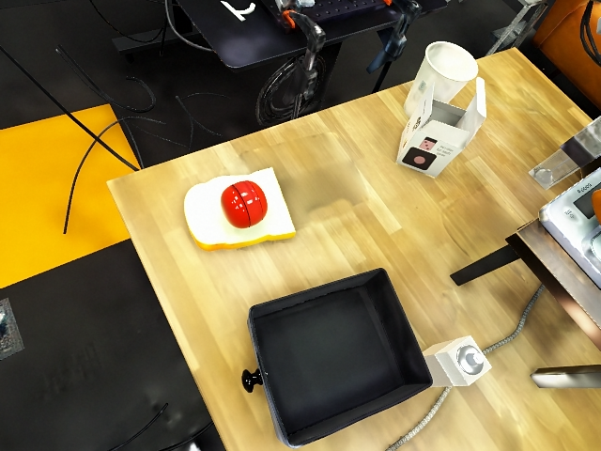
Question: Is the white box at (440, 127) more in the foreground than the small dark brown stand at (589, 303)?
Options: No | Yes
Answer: No

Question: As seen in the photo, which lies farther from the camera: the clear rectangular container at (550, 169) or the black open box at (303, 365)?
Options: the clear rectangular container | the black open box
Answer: the clear rectangular container

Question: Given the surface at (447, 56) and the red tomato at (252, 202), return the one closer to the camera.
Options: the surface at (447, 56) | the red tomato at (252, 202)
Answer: the red tomato at (252, 202)

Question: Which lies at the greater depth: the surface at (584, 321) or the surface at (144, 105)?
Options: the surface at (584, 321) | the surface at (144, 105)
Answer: the surface at (144, 105)

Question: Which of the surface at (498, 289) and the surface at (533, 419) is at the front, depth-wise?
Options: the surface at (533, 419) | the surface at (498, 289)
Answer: the surface at (533, 419)

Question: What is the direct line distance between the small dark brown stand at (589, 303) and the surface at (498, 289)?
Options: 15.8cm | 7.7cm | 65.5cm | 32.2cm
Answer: 15.8cm

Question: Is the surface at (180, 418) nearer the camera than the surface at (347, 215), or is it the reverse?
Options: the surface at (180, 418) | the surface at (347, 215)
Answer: the surface at (347, 215)

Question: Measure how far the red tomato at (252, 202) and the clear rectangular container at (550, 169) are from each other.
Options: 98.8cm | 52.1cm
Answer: 52.1cm

